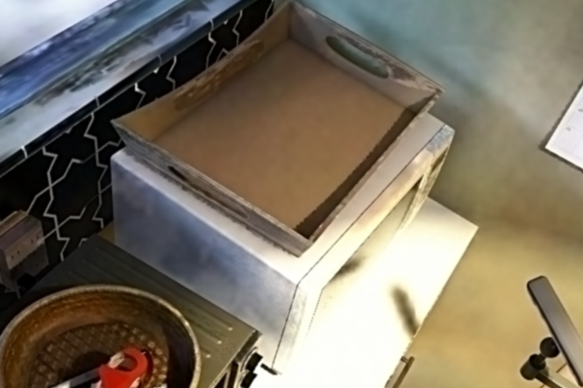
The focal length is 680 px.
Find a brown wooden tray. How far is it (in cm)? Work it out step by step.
Position in the image: (304, 123)
Endpoints: (218, 61), (363, 185)
Span in the image = sqrt((363 - 218)**2 + (185 - 61)**2) = 191 px
True span ~ 34.8 cm
Depth = focal length * true span / span in the image = 680 * 34.8 / 191 = 123.9 cm
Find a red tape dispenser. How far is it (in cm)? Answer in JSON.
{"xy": [125, 385], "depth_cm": 85.5}
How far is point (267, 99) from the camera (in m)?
1.244
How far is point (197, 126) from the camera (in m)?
1.157
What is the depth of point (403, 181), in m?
1.228
